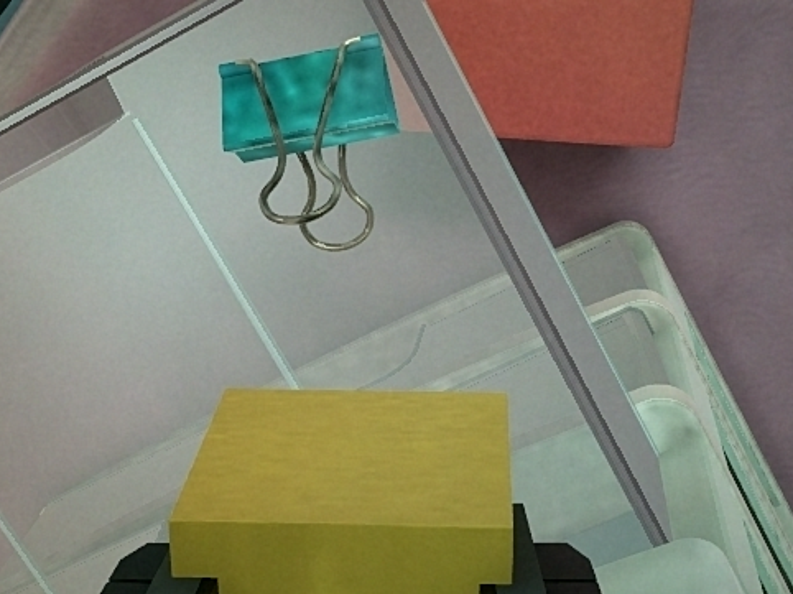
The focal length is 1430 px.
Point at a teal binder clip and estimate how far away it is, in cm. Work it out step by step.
Position in the image: (311, 114)
Opposite edges: (295, 56), (333, 251)
Apparent span = √((333 - 295)² + (251 - 56)²) = 199 px
Physical span ≈ 3.9 cm
Distance from the camera = focal length · physical span / apparent span = 1430 · 3.9 / 199 = 28.0 cm
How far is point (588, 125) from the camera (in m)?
0.33
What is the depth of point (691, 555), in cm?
23.6
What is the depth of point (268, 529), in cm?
14.5
